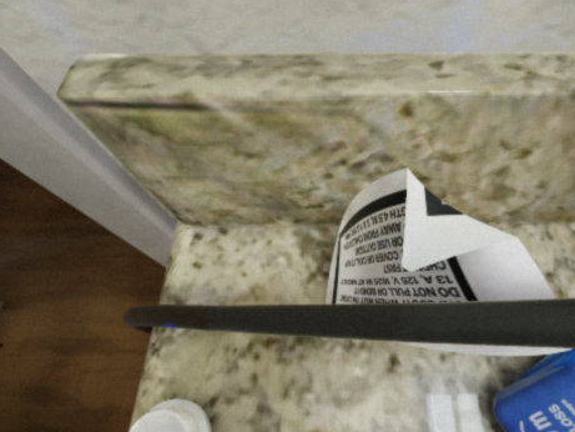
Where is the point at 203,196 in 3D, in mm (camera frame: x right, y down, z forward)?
(-32, -6, 139)

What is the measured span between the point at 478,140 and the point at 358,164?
4.2cm

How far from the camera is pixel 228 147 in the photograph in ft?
0.365

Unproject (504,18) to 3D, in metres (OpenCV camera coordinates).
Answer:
(0.062, -0.054, 0.080)

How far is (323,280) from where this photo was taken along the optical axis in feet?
0.451

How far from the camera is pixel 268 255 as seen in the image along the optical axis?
0.149 m

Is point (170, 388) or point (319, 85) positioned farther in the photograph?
point (170, 388)

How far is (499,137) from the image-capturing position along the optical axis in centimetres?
9.1

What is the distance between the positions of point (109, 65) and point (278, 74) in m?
0.051

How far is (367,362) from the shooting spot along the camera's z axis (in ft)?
0.375

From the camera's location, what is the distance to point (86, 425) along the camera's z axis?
88.6cm

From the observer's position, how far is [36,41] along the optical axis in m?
0.110

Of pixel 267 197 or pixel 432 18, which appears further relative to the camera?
pixel 267 197

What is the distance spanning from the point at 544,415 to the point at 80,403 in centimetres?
118.7

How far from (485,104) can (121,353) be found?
45.46 inches

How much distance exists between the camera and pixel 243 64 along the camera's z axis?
0.323ft

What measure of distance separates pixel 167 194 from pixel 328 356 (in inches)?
3.86

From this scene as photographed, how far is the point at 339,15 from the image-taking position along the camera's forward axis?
8.8 cm

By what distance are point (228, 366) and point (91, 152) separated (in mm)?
104

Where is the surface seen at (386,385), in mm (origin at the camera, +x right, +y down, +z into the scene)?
(42, 72, 108)
